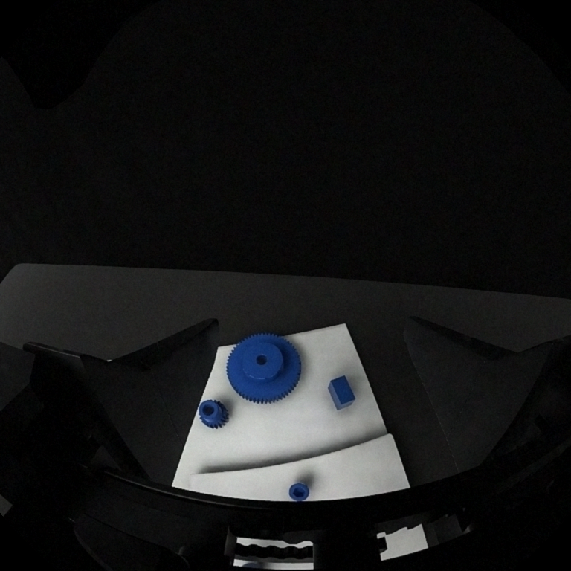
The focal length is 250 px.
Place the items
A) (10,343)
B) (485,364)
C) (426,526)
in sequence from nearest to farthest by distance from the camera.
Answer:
1. (485,364)
2. (426,526)
3. (10,343)

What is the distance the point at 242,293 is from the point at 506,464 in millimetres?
267

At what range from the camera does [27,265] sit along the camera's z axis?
34.0 cm

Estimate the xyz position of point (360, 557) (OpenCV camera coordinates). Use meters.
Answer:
(0.012, 0.043, 0.022)

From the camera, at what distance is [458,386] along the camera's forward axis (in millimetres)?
67

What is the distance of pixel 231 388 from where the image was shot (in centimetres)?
19.5

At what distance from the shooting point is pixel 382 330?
237mm

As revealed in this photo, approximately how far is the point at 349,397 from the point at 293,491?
0.252 ft

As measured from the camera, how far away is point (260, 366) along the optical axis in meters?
0.19

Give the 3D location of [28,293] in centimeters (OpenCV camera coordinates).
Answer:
(-46.2, 1.4, 28.3)

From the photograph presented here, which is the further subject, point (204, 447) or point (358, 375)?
point (358, 375)

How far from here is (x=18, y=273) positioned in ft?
1.06

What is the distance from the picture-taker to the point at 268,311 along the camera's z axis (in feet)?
0.85

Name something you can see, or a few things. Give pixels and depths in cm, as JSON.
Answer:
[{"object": "blue peg", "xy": [337, 385], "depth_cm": 17.1}]

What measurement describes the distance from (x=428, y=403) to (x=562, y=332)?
0.29 m

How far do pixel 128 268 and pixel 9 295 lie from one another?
0.33 m

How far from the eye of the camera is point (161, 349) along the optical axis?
7.0 centimetres

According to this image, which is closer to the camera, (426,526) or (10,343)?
(426,526)
